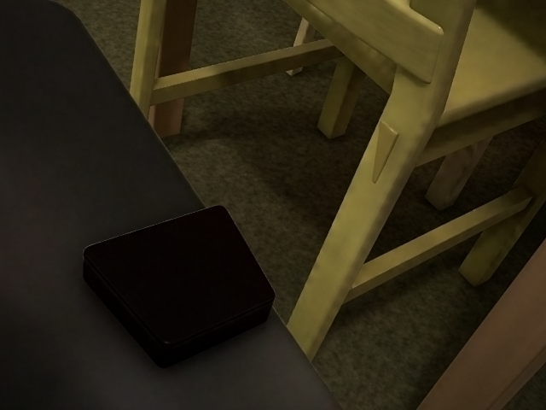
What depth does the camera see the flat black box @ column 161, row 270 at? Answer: 32.4 centimetres
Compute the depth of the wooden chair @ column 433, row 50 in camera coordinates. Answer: 44.5 centimetres
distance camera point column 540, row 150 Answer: 83.2 centimetres
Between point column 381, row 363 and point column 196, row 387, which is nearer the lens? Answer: point column 196, row 387
